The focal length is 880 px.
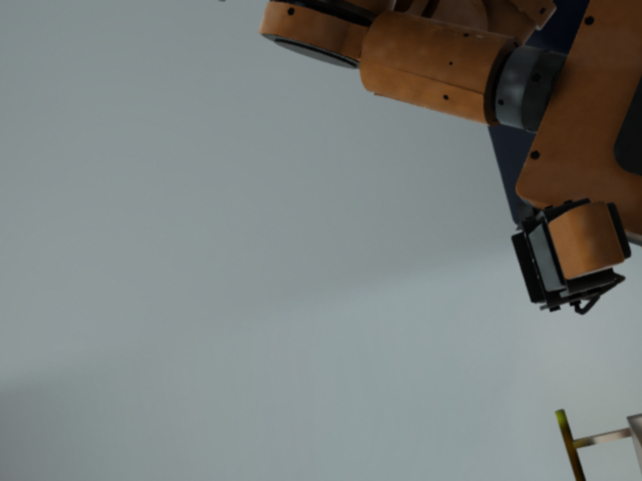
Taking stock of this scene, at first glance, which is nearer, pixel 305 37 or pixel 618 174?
pixel 618 174

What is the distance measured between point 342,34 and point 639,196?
0.20 m

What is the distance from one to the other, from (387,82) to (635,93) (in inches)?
5.58

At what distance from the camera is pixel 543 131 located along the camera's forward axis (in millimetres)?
461

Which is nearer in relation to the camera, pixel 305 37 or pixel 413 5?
pixel 305 37

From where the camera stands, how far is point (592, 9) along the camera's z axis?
46.3 centimetres

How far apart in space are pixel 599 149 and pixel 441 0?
20.8 centimetres

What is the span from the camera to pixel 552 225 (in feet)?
1.14

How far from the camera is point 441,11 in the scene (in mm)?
613

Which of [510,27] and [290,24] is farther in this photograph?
[510,27]

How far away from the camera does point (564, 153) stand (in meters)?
0.45

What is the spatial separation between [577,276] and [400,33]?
0.22 metres

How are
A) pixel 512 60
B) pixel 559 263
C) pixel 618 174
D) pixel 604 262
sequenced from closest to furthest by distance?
pixel 604 262
pixel 559 263
pixel 618 174
pixel 512 60

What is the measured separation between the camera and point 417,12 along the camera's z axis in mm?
592

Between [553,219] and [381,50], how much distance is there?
0.653 ft

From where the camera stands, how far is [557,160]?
45.4 centimetres

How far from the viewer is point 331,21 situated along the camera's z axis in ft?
1.71

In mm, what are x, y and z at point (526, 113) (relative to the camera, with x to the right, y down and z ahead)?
(111, -68, 471)

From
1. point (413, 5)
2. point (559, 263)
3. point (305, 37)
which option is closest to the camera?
point (559, 263)

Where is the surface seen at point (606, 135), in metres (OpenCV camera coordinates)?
(0.146, -0.054, 0.445)

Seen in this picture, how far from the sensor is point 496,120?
505mm

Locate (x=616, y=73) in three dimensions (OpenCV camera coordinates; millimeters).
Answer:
(153, -86, 450)
